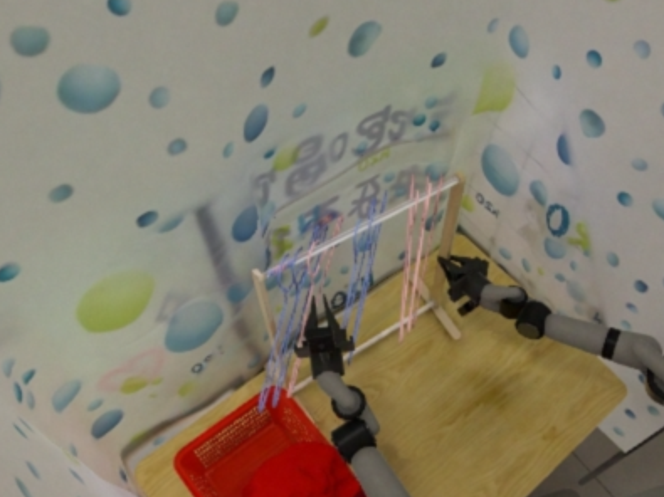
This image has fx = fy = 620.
Q: What depth does the camera see the spot at (526, 470) at?
A: I'd say 1.30 m.
Q: Could you check which is nearer to the camera, the spot at (456, 245) or the clothes rack at (456, 200)?
A: The nearer one is the clothes rack at (456, 200).
Q: Next, the distance between the spot at (491, 276) and the clothes rack at (456, 200).
A: roughly 0.43 m
Q: depth check: the spot at (491, 276) beyond the spot at (562, 336)? Write 1 for yes and 0 for no.
A: 1
Q: what is distance of the spot at (510, 494) to the camera
A: Roughly 1.27 m from the viewpoint.
Q: Please tell me the depth of the spot at (463, 423) as seen from the camera.
A: About 1.36 m from the camera.
